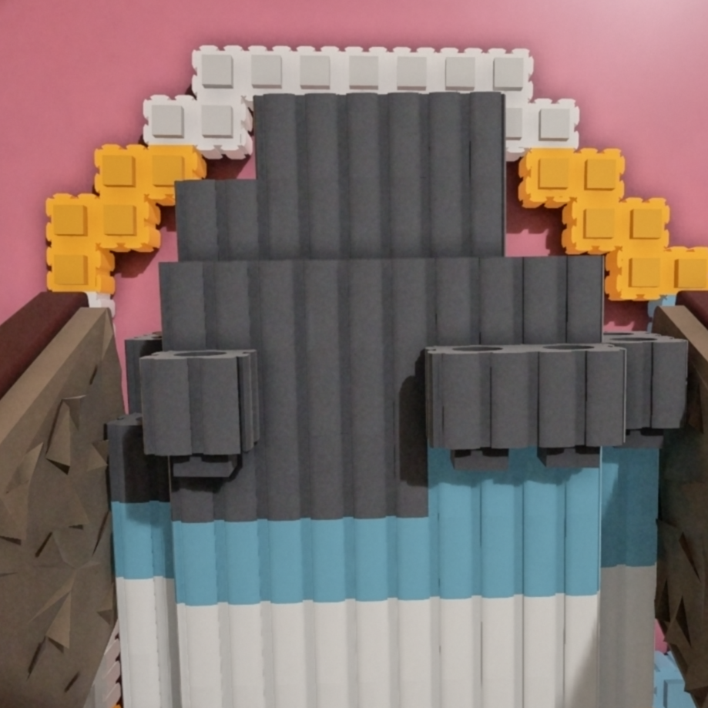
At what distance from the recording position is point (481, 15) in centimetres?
11.3

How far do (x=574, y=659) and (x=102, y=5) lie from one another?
0.096 metres

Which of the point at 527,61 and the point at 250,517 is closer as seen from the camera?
the point at 250,517

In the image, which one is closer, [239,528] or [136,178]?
[239,528]

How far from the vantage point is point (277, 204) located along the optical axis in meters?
0.062

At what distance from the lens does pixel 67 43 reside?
11.4 centimetres

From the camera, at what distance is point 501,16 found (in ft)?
0.371

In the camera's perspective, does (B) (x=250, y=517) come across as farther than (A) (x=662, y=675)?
No

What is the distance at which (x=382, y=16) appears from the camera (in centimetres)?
11.3

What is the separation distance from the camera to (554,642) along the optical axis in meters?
0.059

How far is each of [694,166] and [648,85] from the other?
0.039ft

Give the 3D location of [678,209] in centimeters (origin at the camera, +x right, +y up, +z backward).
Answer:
(4.2, 1.9, -11.3)

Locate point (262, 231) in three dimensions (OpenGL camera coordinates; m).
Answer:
(-0.006, 0.009, -0.063)

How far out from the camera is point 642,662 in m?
0.065

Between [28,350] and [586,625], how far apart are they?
0.133ft

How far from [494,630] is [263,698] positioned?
16 millimetres

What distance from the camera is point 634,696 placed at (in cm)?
6.5

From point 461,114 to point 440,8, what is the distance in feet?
0.190

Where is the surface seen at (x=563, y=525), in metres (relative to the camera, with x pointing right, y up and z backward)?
(0.014, -0.011, -0.059)

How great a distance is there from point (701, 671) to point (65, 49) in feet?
0.331

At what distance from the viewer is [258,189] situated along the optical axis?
0.063 meters
